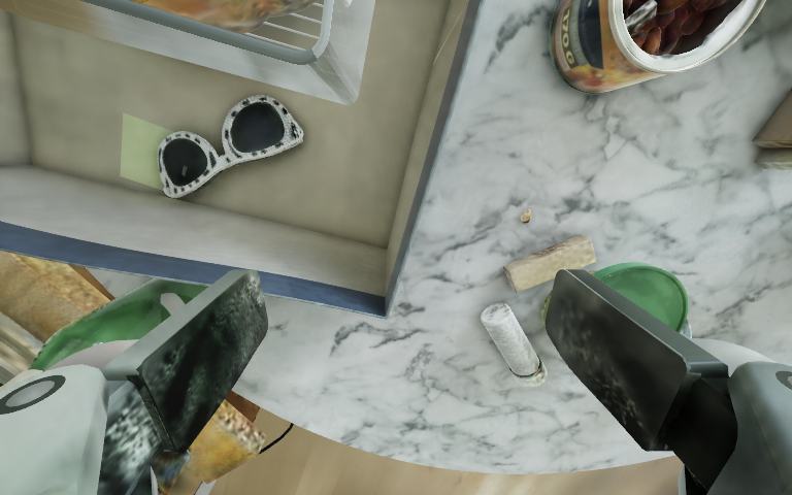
Length of the whitish cylinder at (530, 368)?
3 inches
Edge to edge, how wide is the whitish cylinder at (530, 368)?
1 inch
Can you see whether the sunglasses or the whitish cylinder at (530, 368) is farther from the camera?
The whitish cylinder
